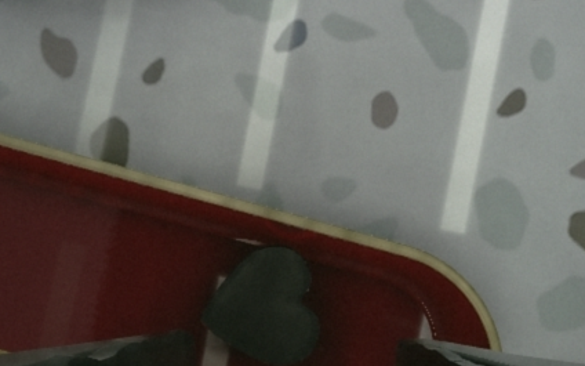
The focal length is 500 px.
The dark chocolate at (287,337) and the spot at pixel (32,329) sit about 2.6 in from each other.
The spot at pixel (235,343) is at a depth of 4.6 in.
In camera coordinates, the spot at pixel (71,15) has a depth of 5.4 in.
